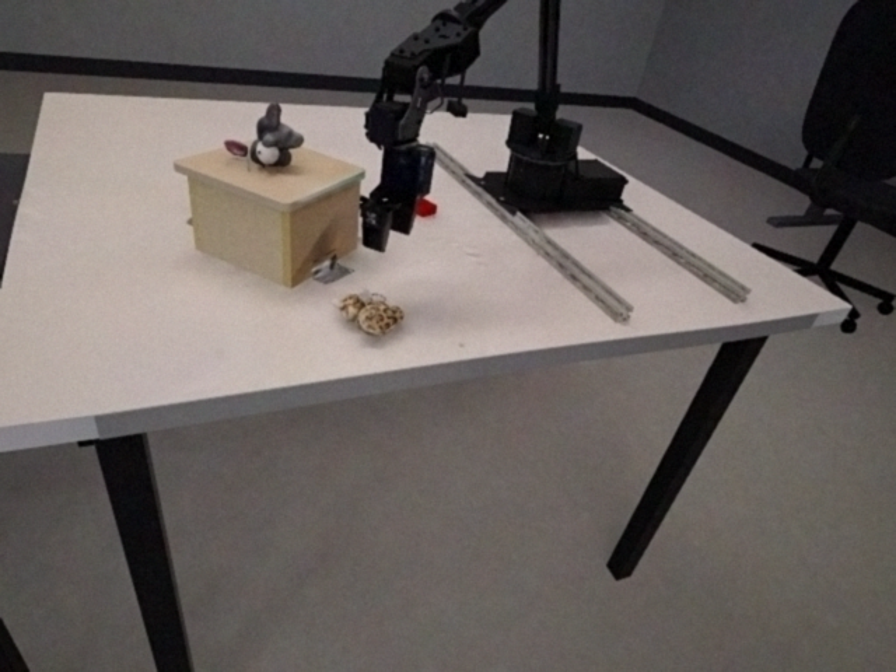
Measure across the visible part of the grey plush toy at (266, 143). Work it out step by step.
True size ≈ 6.0 cm
Edge pixels: (246, 161), (289, 126)
Size in pixels = √((289 − 246)² + (161 − 126)²) = 55 px
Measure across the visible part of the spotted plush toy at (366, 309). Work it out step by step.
True size ≈ 5.7 cm
Edge pixels: (347, 295), (391, 327)
Size in pixels = √((391 − 347)² + (327 − 295)²) = 54 px
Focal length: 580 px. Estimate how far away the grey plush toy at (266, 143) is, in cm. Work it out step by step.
Distance from the camera = focal length × true size ÷ size in pixels = 580 × 6.0 ÷ 55 = 63.3 cm
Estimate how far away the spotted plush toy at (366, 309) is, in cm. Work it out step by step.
Distance from the camera = focal length × true size ÷ size in pixels = 580 × 5.7 ÷ 54 = 61.2 cm
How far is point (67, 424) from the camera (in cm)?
45.0
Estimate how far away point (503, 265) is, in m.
0.768
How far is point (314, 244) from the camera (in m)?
0.651
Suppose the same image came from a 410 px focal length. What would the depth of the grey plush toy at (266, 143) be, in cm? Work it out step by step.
Distance from the camera = focal length × true size ÷ size in pixels = 410 × 6.0 ÷ 55 = 44.7 cm
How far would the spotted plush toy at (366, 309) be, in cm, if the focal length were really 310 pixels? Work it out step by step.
Distance from the camera = focal length × true size ÷ size in pixels = 310 × 5.7 ÷ 54 = 32.7 cm
